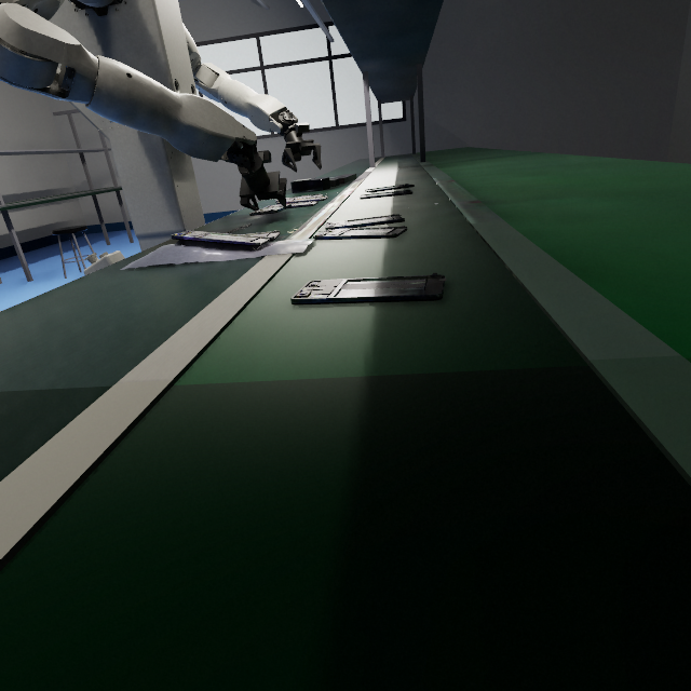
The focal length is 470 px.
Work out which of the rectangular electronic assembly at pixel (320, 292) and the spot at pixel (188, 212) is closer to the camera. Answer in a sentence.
That's the rectangular electronic assembly at pixel (320, 292).

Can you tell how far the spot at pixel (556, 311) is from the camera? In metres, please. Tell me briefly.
0.403 meters.

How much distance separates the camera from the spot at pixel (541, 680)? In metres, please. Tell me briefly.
Somewhere near 0.140 meters.

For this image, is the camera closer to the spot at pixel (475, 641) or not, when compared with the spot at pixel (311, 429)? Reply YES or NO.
YES

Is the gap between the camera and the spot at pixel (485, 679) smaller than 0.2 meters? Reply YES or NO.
YES

